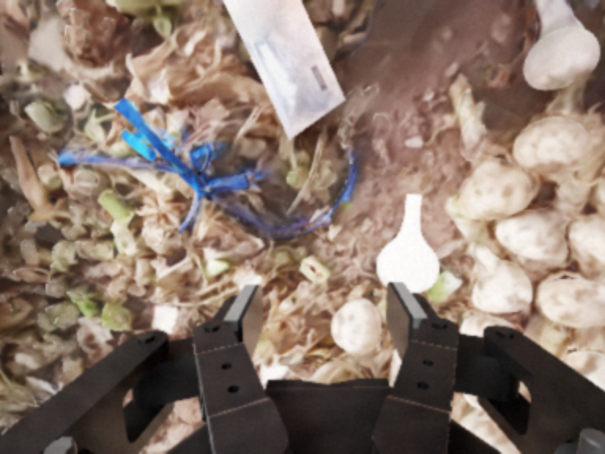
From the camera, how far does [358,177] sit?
11.27 inches

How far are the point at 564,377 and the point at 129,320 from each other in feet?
1.05

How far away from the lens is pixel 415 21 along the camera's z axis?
270 millimetres

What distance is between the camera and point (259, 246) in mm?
286

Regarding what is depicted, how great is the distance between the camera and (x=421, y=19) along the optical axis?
0.27m

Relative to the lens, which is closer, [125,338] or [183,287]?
[183,287]

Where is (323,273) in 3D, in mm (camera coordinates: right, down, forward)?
(20, 41, 300)

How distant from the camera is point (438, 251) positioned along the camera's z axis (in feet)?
0.93

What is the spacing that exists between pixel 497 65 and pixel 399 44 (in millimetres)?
79

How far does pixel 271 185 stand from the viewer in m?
0.28

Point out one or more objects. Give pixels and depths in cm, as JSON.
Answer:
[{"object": "garlic bulb", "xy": [361, 327], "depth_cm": 25.5}, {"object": "cleaver", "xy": [287, 22], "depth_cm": 23.9}]

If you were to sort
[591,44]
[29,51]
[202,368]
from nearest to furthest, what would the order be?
[202,368] → [591,44] → [29,51]

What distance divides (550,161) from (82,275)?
0.38 metres

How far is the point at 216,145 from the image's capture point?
0.830 ft

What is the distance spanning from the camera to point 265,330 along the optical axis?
0.928ft

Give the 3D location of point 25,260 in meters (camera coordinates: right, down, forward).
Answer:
(-0.231, 0.029, 0.304)

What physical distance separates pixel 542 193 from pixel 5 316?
0.43 metres

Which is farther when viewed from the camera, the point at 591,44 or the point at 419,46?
the point at 419,46
